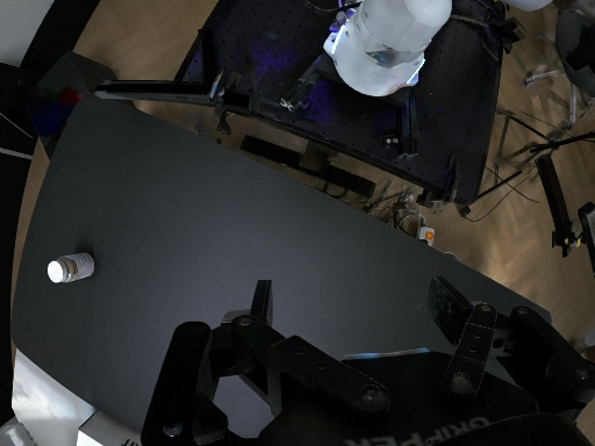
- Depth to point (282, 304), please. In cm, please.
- About 56.2 centimetres.
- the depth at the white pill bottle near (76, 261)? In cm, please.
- The depth is 47.6 centimetres.
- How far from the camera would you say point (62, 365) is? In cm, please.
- It's roughly 53.6 centimetres from the lens.
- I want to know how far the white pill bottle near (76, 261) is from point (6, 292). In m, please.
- ~1.455 metres
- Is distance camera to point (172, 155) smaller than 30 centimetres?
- Nope.
